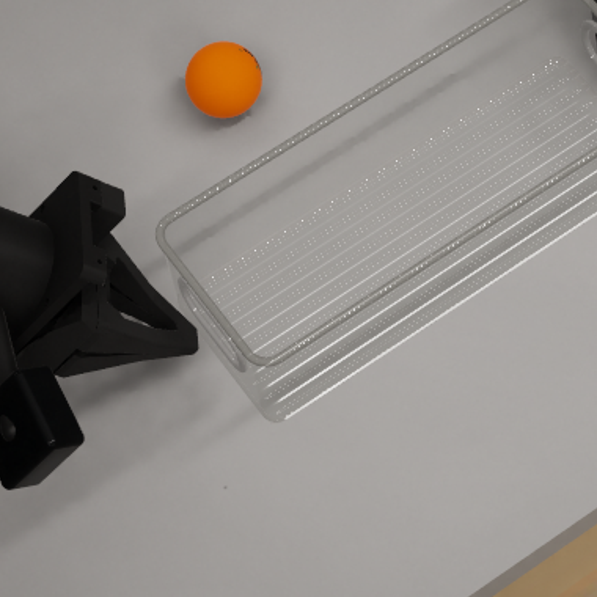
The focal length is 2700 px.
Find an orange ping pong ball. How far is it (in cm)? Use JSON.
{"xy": [236, 88], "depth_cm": 140.9}
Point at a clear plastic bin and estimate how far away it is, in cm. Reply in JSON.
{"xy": [432, 151], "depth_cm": 142.2}
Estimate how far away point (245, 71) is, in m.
1.41
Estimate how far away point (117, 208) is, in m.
1.28
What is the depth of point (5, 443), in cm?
122.0
